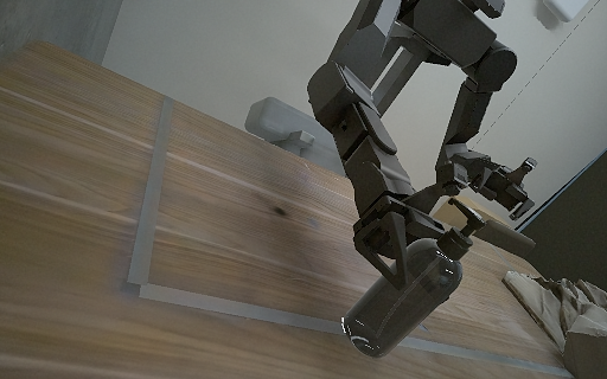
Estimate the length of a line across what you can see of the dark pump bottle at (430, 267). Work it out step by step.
Real span ≈ 19.9 cm
Edges: (357, 349), (479, 214)
Apparent span = √((479 - 357)² + (349 - 214)²) = 182 px
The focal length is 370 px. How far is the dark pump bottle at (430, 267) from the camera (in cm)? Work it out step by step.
Distance = focal length × real span / apparent span = 370 × 19.9 / 182 = 40.5 cm
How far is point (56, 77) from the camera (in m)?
0.553
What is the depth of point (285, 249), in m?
0.525
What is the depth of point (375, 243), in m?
0.425
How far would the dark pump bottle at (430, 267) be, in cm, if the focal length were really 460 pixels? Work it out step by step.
Distance = focal length × real span / apparent span = 460 × 19.9 / 182 = 50.3 cm
